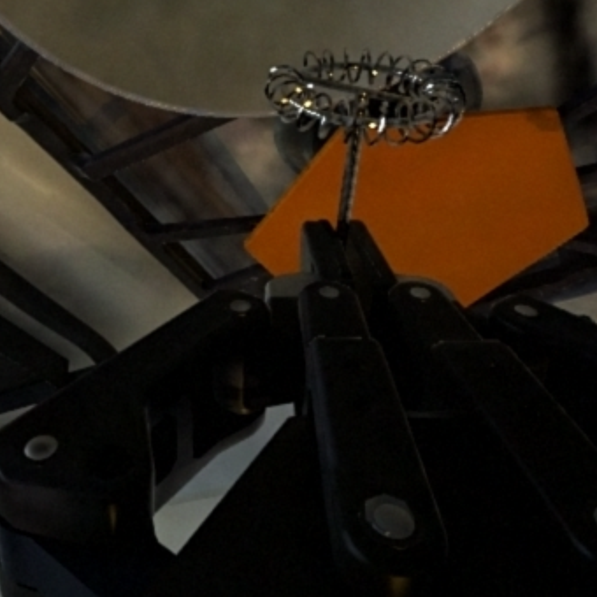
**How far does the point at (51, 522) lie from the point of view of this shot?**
approx. 0.079 meters

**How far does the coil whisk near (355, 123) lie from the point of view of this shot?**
approx. 0.113 meters

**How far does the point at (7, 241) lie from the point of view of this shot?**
approx. 0.392 meters

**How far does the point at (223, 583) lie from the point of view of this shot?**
approx. 0.073 meters

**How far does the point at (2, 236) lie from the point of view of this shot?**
approx. 0.387 meters

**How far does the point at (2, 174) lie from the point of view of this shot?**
approx. 0.338 meters

